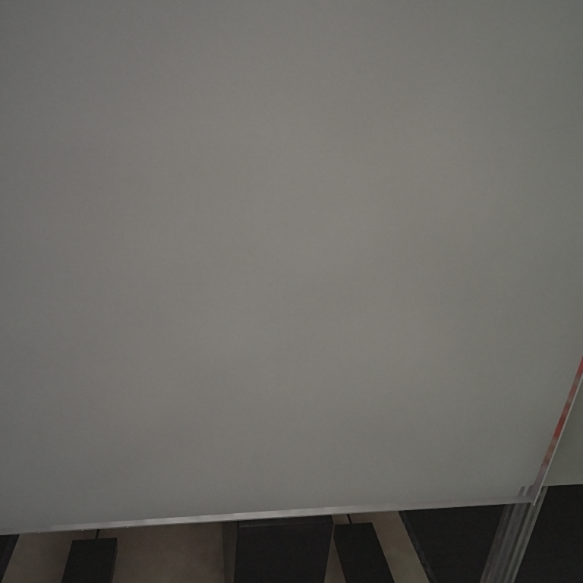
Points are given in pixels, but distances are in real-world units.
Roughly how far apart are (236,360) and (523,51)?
0.621 meters

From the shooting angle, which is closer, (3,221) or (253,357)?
(3,221)

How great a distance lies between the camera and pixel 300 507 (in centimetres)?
103.6

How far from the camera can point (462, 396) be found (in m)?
0.974

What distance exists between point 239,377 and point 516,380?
20.53 inches

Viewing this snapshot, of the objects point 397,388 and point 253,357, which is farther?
point 397,388

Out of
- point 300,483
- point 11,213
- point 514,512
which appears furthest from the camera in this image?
point 514,512

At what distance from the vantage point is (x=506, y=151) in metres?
0.787

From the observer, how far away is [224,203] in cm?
74.3

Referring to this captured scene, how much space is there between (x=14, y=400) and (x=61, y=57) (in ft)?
1.692

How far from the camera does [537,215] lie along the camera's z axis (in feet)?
2.771

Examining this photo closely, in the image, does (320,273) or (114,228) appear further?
(320,273)

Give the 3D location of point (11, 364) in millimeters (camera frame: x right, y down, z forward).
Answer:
(-425, 111, 796)

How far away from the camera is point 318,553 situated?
1.161 meters

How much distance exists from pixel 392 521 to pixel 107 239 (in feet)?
4.593

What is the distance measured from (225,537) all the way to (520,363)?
0.960 metres

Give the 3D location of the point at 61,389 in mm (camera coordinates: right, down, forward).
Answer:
(-362, 154, 826)

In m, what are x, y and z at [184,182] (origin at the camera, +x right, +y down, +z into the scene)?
(-0.148, -0.150, 0.722)

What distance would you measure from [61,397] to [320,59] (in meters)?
0.637

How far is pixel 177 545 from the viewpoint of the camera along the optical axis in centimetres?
154.5

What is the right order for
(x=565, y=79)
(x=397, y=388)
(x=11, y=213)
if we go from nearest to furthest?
1. (x=11, y=213)
2. (x=565, y=79)
3. (x=397, y=388)

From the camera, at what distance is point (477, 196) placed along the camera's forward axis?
809mm

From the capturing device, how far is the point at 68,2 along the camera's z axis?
0.615m
